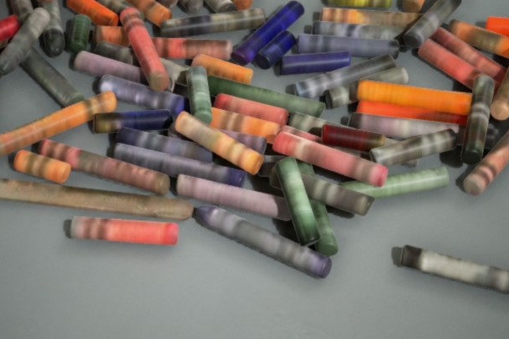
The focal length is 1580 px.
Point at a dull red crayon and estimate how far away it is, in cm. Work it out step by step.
Location: (121, 169)
Endpoints: (38, 147), (169, 186)
Span in the image = √((169 - 38)² + (186 - 147)²) = 137 px
Real span ≈ 5.4 cm
Distance = focal length · real span / span in the image = 1580 · 5.4 / 137 = 62.3 cm
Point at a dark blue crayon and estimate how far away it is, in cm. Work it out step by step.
Location: (130, 120)
Endpoints: (93, 123), (173, 119)
Span in the image = √((173 - 93)² + (123 - 119)²) = 80 px
Real span ≈ 3.1 cm
Distance = focal length · real span / span in the image = 1580 · 3.1 / 80 = 61.2 cm
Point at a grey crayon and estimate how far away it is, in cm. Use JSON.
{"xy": [388, 155], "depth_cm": 59.9}
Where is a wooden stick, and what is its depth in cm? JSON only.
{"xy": [57, 194], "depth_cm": 59.8}
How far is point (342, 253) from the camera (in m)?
0.586
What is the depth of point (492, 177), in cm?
60.6
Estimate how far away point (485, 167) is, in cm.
60.6
